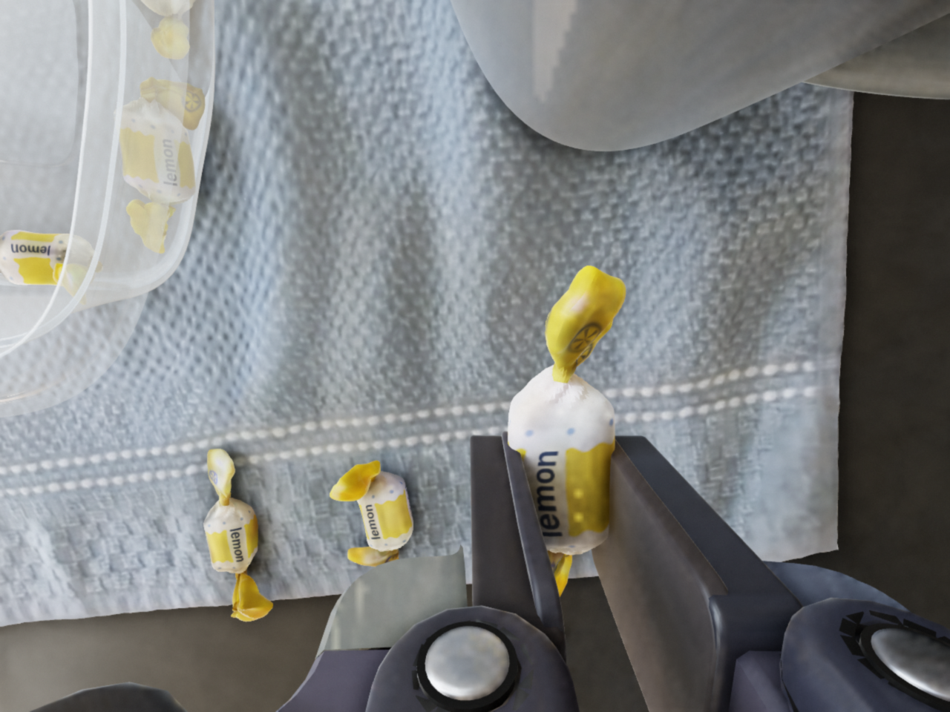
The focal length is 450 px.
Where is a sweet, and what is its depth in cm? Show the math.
Location: (567, 424)
Endpoints: (508, 417), (614, 425)
Size in pixels = √((614 − 508)² + (425 − 417)²) = 106 px
Physical size ≈ 1.4 cm
Distance = focal length × physical size / size in pixels = 450 × 1.4 / 106 = 5.9 cm
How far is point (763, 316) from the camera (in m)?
0.134
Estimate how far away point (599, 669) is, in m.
0.170
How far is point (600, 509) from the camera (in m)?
0.060
